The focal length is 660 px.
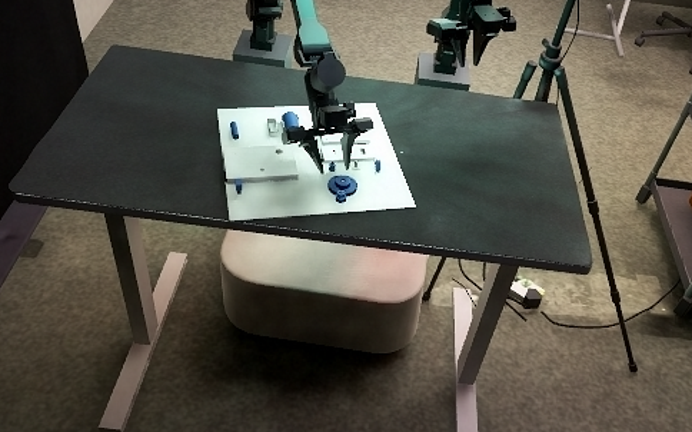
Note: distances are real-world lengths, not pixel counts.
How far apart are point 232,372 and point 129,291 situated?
0.411 m

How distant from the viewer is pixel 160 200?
1.345m

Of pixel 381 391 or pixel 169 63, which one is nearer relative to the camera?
pixel 169 63

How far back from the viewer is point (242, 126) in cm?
154.0

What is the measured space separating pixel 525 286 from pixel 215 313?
3.624 feet

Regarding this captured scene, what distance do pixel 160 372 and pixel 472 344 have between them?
95.4cm

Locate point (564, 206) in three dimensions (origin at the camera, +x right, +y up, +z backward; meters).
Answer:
(0.478, 0.020, -1.435)

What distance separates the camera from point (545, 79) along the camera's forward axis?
1.712m

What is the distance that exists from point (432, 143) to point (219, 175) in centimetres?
50.1

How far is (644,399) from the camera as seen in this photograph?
2.107 metres

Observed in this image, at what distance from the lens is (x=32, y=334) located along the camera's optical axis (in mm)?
2118

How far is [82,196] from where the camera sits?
4.384ft

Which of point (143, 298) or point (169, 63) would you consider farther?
point (143, 298)

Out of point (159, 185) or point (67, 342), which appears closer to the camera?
point (159, 185)

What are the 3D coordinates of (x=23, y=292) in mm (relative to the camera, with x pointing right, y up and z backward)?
(-1067, -255, -2235)

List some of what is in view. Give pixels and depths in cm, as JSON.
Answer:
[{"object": "light stand", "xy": [551, 66], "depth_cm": 166.7}]

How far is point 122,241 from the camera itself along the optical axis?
1772 mm

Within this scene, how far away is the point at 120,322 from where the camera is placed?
7.138ft
